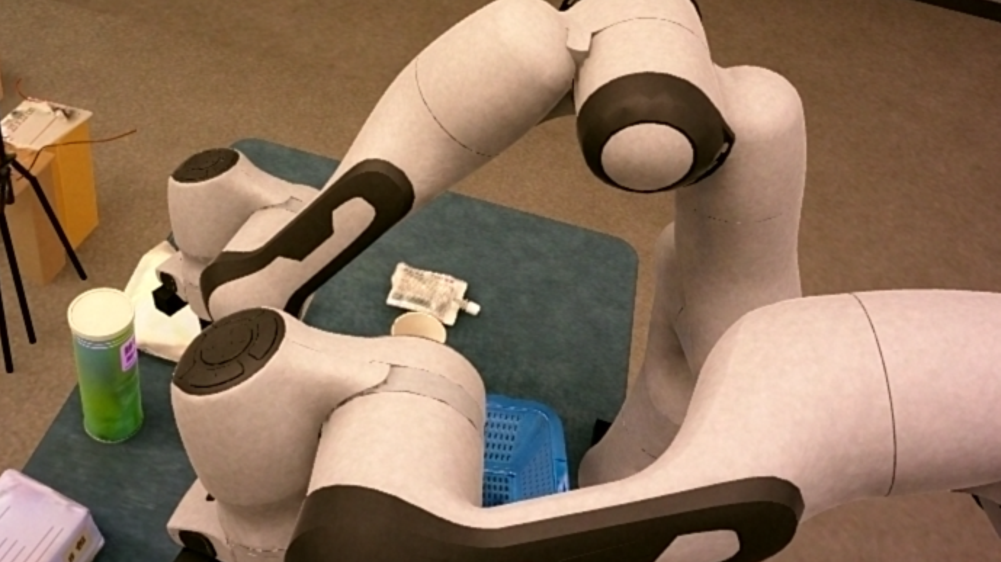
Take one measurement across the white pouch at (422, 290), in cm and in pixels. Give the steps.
True size ≈ 11.6 cm
Endpoints: (392, 280), (467, 305)
Apparent size = sqrt((467 - 392)^2 + (305 - 280)^2) = 79 px
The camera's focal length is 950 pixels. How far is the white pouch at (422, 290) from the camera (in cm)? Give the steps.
Depth = focal length * true size / apparent size = 950 * 11.6 / 79 = 139.5 cm
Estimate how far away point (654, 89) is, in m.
0.686
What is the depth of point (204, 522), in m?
0.618
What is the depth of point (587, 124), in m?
0.709
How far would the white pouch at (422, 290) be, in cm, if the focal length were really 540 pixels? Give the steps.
Depth = focal length * true size / apparent size = 540 * 11.6 / 79 = 79.3 cm
